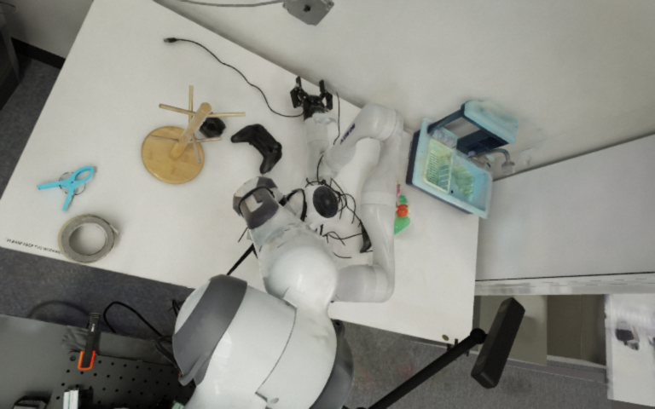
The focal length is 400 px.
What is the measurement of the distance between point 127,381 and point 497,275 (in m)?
1.369

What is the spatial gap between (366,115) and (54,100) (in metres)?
0.771

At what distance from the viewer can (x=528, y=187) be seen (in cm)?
157.9

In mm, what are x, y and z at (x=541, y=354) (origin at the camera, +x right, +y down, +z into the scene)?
(1135, 800, 2101)

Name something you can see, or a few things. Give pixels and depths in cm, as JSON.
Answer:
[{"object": "blue toy kitchen sink", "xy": [468, 198], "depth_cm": 166.7}, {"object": "wooden mug tree", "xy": [185, 154], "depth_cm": 109.7}, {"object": "toy dish rack", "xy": [436, 152], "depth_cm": 154.5}, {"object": "black game controller", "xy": [270, 149], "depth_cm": 119.6}, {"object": "blue clip", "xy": [72, 186], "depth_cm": 93.8}, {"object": "grey duct tape roll", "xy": [94, 220], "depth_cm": 90.4}]

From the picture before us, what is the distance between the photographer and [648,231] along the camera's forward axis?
1.186 m

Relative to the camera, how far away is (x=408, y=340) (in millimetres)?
2264

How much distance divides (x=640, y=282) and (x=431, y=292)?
63.1cm

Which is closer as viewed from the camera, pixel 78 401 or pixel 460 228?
pixel 78 401

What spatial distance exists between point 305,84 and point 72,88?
690 mm

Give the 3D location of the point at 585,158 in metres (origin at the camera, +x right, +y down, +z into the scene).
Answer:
(0.914, -0.165, 1.400)

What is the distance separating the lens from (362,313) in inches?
51.94

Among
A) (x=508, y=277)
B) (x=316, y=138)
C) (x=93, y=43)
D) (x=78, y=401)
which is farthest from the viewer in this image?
(x=508, y=277)

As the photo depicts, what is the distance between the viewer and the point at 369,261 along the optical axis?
137.2 cm

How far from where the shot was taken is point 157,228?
3.407 feet

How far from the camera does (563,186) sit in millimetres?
1452

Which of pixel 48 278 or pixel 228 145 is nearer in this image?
pixel 228 145

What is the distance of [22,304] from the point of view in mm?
1443
